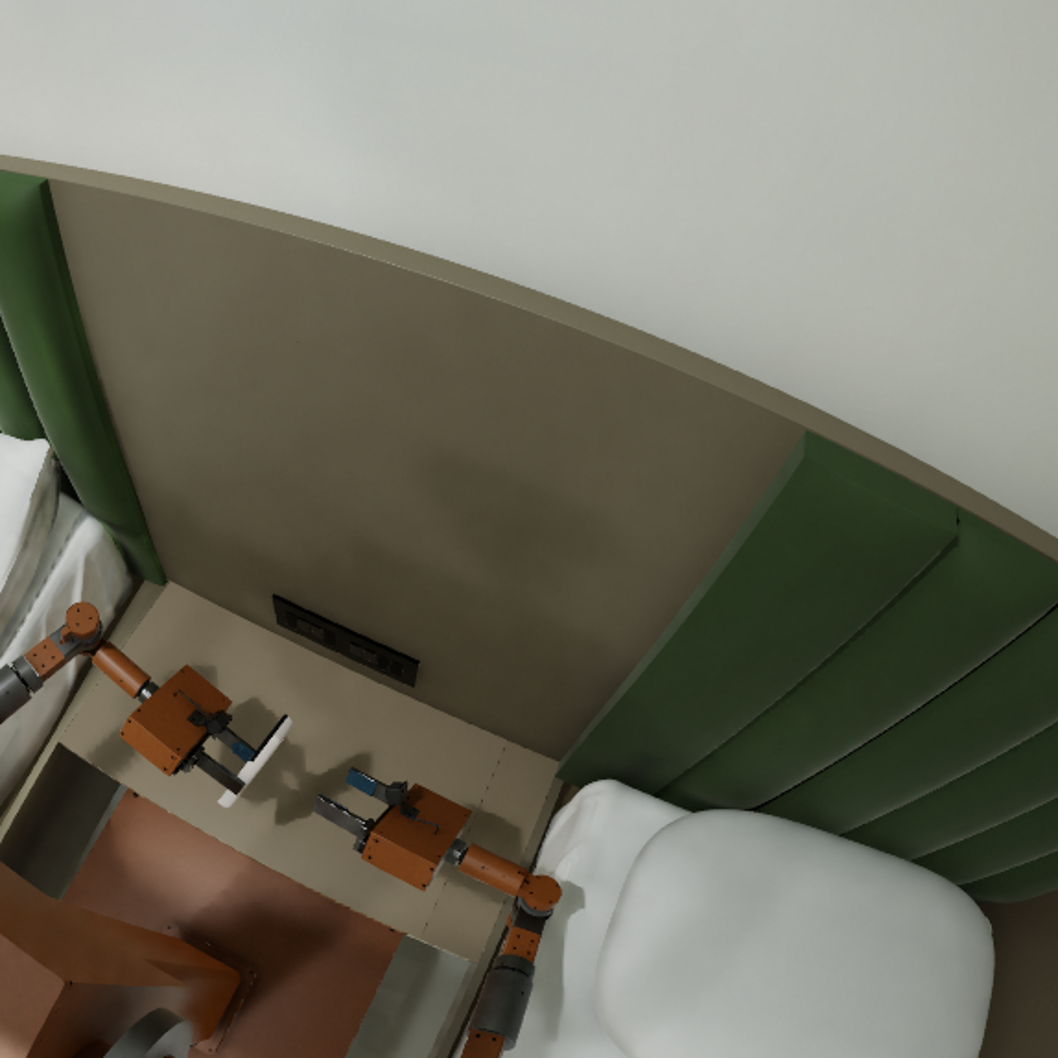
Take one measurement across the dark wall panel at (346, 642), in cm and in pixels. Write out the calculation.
Actual size ~ 26.6 cm
Endpoints: (275, 609), (418, 675)
Apparent size = sqrt((418 - 275)**2 + (675 - 609)**2) = 157 px
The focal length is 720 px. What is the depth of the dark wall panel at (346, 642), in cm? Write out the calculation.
Distance from the camera = focal length * actual size / apparent size = 720 * 26.6 / 157 = 122.0 cm
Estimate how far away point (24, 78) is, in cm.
57.1
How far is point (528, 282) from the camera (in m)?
0.578
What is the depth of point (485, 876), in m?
0.823
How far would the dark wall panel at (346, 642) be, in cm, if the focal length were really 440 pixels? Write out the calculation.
Distance from the camera = focal length * actual size / apparent size = 440 * 26.6 / 157 = 74.5 cm
